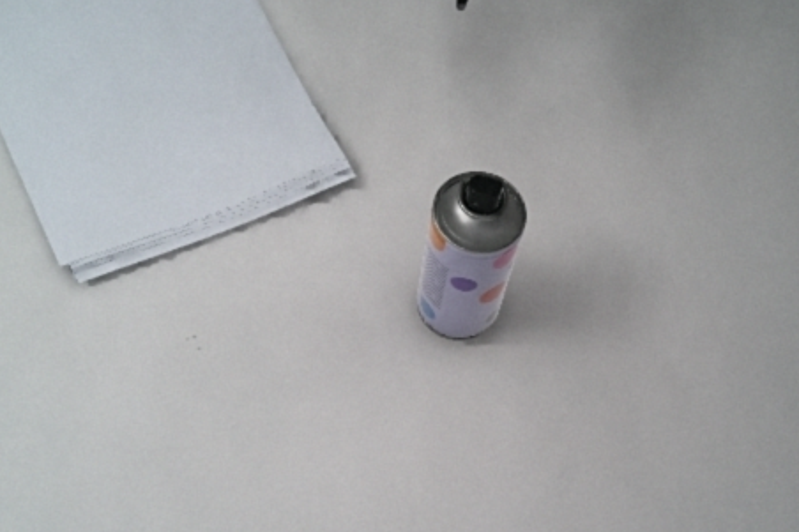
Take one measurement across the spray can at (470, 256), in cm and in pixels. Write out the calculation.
True span ≈ 5.8 cm
Edges: (424, 247), (513, 265)
Span in the image = √((513 - 424)² + (265 - 247)²) = 91 px
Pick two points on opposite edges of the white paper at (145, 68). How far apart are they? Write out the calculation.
True span ≈ 21.9 cm
Edges: (1, 132), (265, 17)
Span in the image = √((265 - 1)² + (132 - 17)²) = 288 px
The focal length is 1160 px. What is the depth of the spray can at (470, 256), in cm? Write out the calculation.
Distance = focal length · true span / span in the image = 1160 · 5.8 / 91 = 73.9 cm
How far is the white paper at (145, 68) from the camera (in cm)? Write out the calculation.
Distance = focal length · true span / span in the image = 1160 · 21.9 / 288 = 88.2 cm
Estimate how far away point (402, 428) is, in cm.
79.0
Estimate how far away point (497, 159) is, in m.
0.898
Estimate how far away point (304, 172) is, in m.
0.852
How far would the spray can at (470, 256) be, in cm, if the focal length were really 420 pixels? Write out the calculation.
Distance = focal length · true span / span in the image = 420 · 5.8 / 91 = 26.8 cm
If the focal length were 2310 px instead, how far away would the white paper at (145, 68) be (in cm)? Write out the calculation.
Distance = focal length · true span / span in the image = 2310 · 21.9 / 288 = 175.7 cm
